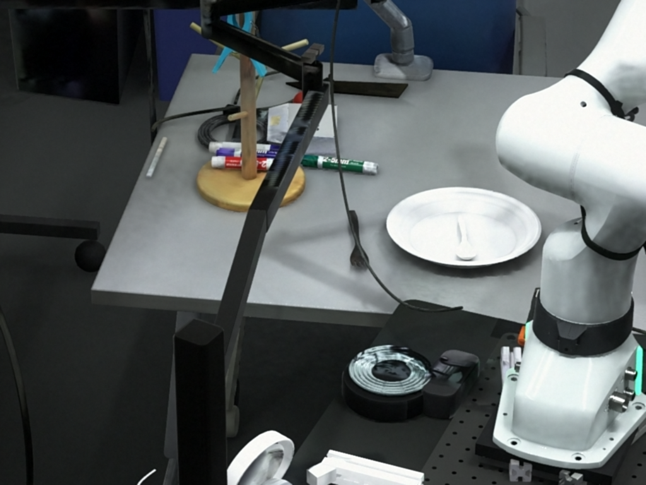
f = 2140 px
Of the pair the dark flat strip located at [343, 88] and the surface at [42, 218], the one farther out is the surface at [42, 218].
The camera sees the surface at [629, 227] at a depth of 2.45 meters.
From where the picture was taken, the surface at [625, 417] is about 2.61 meters away.
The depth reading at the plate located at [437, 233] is 3.19 meters.
